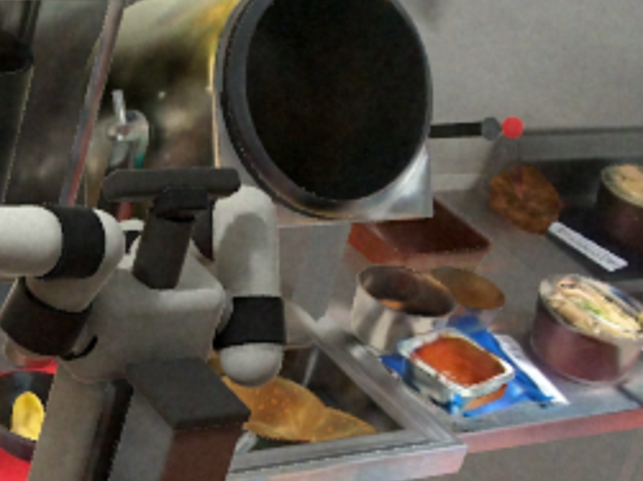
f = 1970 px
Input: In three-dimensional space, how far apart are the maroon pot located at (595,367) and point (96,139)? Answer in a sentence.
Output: I get 1.02 meters.
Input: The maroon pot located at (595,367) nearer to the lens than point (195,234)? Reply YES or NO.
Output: NO.
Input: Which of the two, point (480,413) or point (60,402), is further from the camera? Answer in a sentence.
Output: Point (480,413) is deeper.
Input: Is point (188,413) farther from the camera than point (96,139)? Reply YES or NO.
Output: NO.
